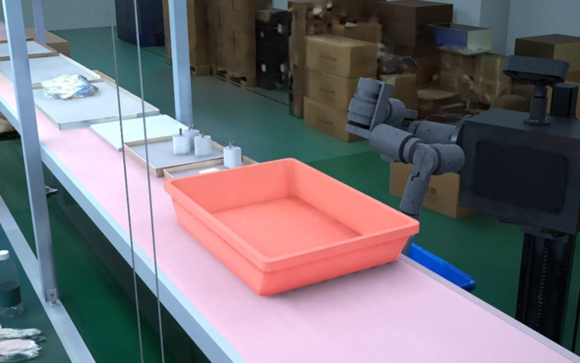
(1) depth from camera for the power adapter near (235, 156)
(Unit: centimetres)
Solution: Approximately 171 cm
(2) What's the z-distance of the coral red bin near (251, 225) from the camera in centimetres?
Solution: Approximately 140 cm
(3) What is the depth value of the spot at (22, 205) in centimetres?
Solution: Approximately 288 cm
(4) Which lies at the greater depth: the spot at (174, 184) or the spot at (348, 341)?
Solution: The spot at (174, 184)
(5) How much farther away does the spot at (72, 295) sit than the spot at (389, 292) in centimetres?
Solution: Approximately 101 cm
(6) Does the gap between the lens and the spot at (337, 254) exceed 260 cm? Return a boolean.
Solution: False
(7) What's the distance from my viewpoint to the spot at (182, 41) in centimetres?
Solution: Approximately 208 cm
